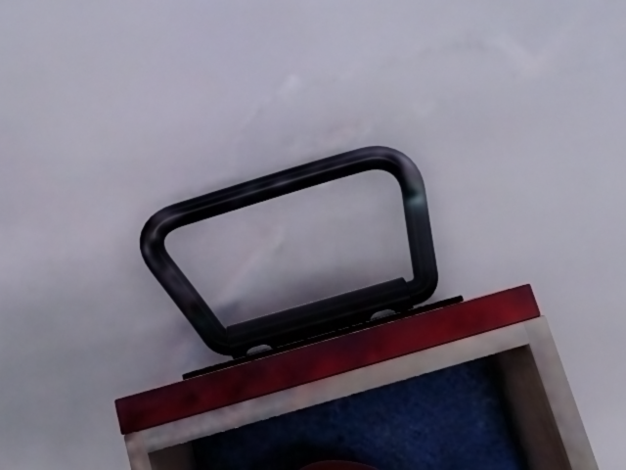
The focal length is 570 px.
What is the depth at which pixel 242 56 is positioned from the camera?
259 millimetres

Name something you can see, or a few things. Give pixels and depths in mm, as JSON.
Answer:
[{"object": "drawer", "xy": [406, 340], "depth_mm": 149}]

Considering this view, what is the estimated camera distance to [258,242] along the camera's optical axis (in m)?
0.244

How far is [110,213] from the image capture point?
24.8cm

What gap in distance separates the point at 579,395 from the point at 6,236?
248mm

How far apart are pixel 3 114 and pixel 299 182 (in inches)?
5.91

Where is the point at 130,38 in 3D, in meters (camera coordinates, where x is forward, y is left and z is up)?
(0.262, 0.083, 0.089)

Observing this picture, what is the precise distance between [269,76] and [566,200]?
0.459 feet

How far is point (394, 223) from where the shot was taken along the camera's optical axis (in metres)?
0.244

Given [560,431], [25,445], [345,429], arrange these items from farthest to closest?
[25,445]
[345,429]
[560,431]

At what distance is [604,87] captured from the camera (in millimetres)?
253

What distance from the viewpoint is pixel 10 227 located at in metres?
0.248

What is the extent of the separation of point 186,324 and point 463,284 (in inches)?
4.59

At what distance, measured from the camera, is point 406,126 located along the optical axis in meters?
0.252

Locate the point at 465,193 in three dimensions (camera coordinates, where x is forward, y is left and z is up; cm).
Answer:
(24.6, -6.5, 1.8)

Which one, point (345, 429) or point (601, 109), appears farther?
point (601, 109)

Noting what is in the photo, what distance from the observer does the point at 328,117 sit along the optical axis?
9.97 inches

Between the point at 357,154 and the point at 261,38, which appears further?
the point at 261,38
